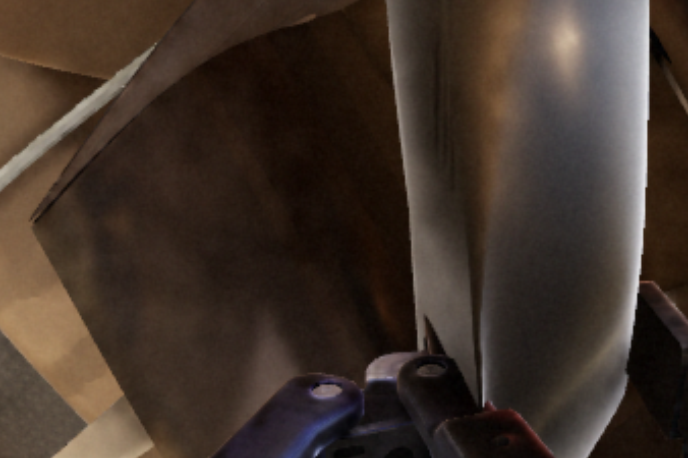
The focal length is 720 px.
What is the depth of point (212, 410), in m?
0.207
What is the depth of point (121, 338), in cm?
18.6
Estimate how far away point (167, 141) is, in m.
0.235
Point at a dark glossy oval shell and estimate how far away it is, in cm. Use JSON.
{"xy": [550, 167], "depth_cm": 11.0}
